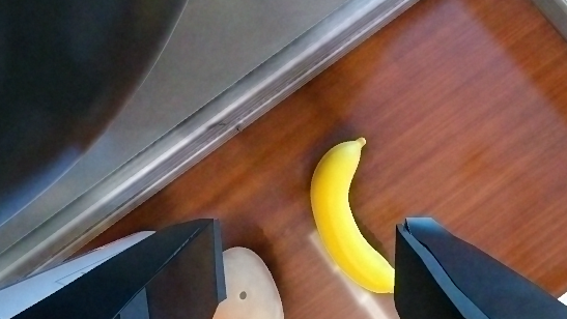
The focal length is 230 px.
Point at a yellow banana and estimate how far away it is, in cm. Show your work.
Pixel: (337, 177)
Edges: (332, 147), (364, 287)
Size in pixels = √((364 - 332)² + (287 - 147)²) = 144 px
Actual size ≈ 7.6 cm
Depth = focal length · actual size / size in pixels = 230 · 7.6 / 144 = 12.1 cm
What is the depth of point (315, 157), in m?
0.151
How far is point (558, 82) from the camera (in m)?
0.150
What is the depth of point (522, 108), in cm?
14.9
